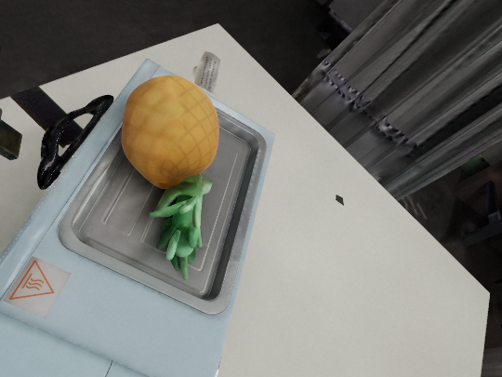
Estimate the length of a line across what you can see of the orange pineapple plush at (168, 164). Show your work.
Physical span ≈ 6.6 cm
Edges: (132, 164), (209, 165)
Span in the image = √((209 - 132)² + (165 - 164)²) = 77 px
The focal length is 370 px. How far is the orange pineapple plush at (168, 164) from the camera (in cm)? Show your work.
Distance from the camera = focal length × physical span / span in the image = 370 × 6.6 / 77 = 31.7 cm
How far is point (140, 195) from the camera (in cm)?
34.0
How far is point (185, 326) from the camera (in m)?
0.289
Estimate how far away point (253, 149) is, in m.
0.436
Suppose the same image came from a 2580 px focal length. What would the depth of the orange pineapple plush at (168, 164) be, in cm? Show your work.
Distance from the camera = focal length × physical span / span in the image = 2580 × 6.6 / 77 = 221.1 cm
